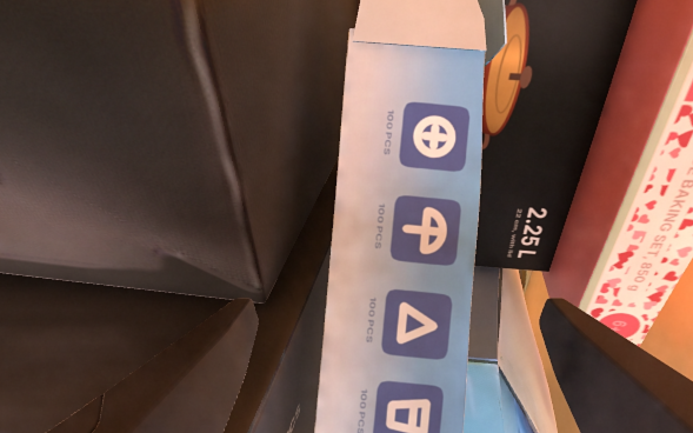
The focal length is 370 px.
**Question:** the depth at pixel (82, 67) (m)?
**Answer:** 0.112

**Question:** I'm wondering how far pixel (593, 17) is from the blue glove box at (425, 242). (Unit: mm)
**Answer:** 210

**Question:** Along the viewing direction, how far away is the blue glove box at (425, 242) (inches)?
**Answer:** 5.8

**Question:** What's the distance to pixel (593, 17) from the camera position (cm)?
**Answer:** 22.7

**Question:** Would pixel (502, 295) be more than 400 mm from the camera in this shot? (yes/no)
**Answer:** no

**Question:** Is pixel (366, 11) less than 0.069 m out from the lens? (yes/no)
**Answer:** no

